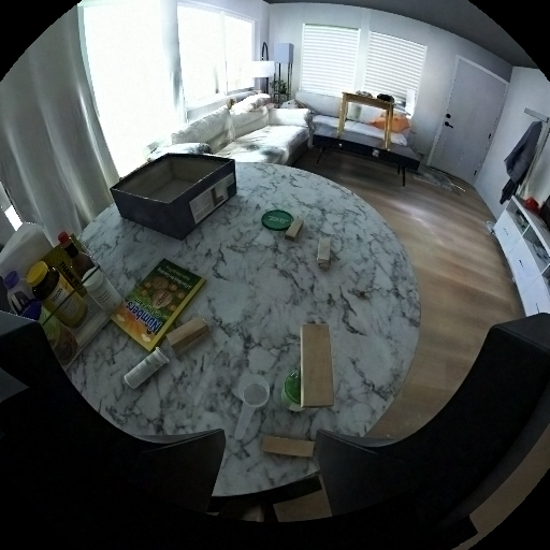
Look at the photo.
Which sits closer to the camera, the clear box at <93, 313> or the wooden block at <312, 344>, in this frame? The wooden block.
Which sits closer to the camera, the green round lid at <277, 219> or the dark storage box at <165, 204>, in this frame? The dark storage box.
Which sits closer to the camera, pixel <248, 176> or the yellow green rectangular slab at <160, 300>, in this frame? The yellow green rectangular slab at <160, 300>.
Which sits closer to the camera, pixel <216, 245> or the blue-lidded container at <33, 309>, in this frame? The blue-lidded container at <33, 309>.
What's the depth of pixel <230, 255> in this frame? 53.0 cm.
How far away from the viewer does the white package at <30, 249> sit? 27.7 cm.
